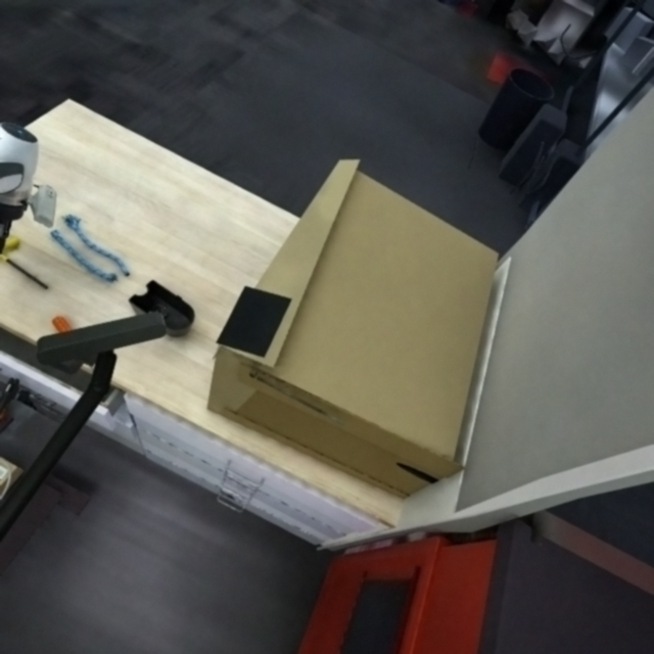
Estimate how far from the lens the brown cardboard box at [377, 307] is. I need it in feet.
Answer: 3.5 feet.
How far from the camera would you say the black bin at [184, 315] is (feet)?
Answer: 4.2 feet.
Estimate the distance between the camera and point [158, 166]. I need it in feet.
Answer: 5.0 feet.
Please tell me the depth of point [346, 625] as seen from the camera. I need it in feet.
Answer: 4.1 feet.
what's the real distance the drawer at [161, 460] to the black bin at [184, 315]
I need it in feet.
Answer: 2.3 feet.
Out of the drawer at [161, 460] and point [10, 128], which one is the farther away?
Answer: The drawer at [161, 460].
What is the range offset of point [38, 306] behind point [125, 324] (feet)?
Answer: 1.7 feet.
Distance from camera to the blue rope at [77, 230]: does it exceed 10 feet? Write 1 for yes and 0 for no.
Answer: 0
